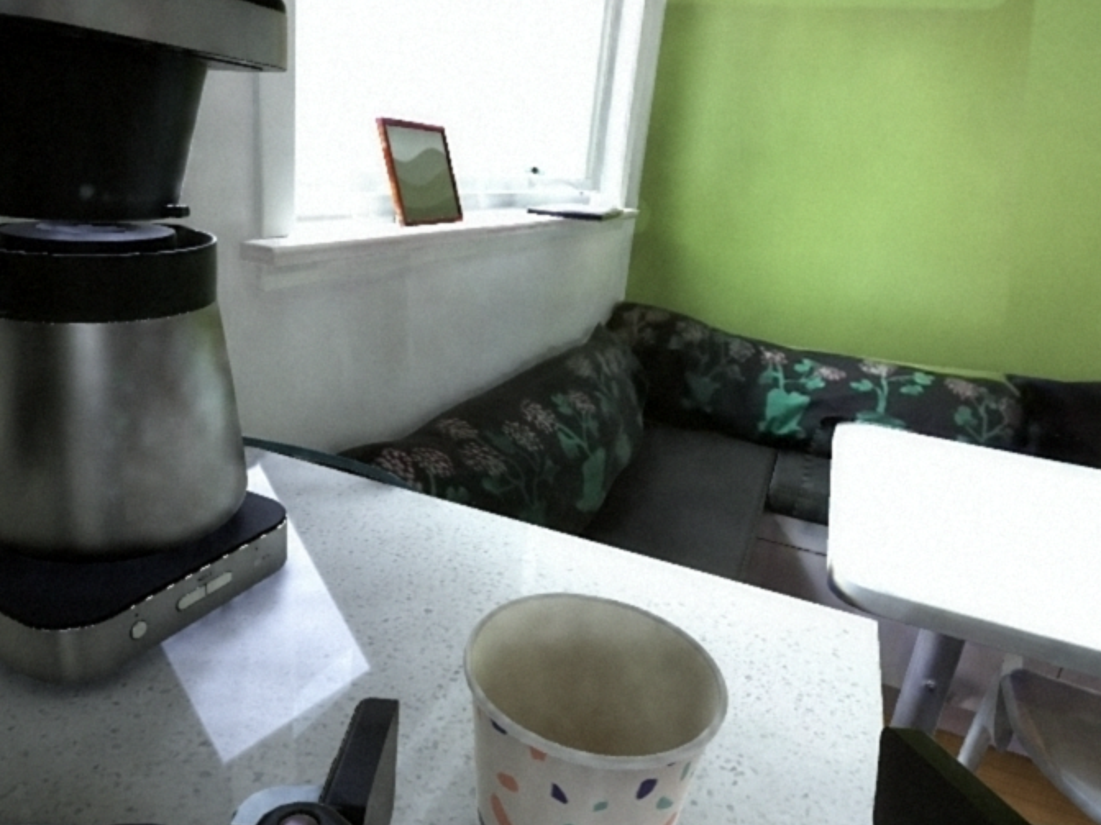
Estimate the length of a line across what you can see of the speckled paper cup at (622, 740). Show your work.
Real span ≈ 7.5 cm
Edges: (474, 740), (710, 740)
Apparent span = 710 − 474 = 236 px
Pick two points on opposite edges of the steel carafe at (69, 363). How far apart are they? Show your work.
Real span ≈ 16.3 cm
Edges: (60, 254), (88, 564)
Apparent span = √((88 − 60)² + (564 − 254)²) = 311 px
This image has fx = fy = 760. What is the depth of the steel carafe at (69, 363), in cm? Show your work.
Distance = focal length × real span ÷ apparent span = 760 × 16.3 ÷ 311 = 39.8 cm
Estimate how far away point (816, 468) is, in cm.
188.0
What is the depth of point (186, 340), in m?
0.42
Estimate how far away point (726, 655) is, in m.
0.46
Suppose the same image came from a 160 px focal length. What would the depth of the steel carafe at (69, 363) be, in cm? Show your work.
Distance = focal length × real span ÷ apparent span = 160 × 16.3 ÷ 311 = 8.4 cm
